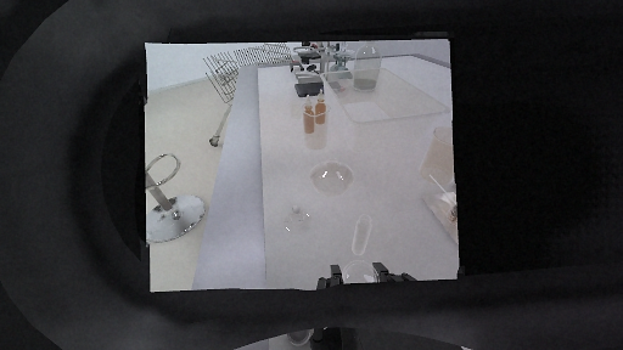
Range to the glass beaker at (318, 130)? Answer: about 47.6 cm
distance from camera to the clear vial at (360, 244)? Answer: about 27.9 cm
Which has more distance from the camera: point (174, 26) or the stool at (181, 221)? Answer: the stool at (181, 221)
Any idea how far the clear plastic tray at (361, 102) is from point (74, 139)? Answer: about 80.3 cm
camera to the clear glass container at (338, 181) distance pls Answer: about 36.6 cm
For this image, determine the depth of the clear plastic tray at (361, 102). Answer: about 74.4 cm
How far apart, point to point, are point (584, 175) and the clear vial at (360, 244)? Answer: about 28.7 cm
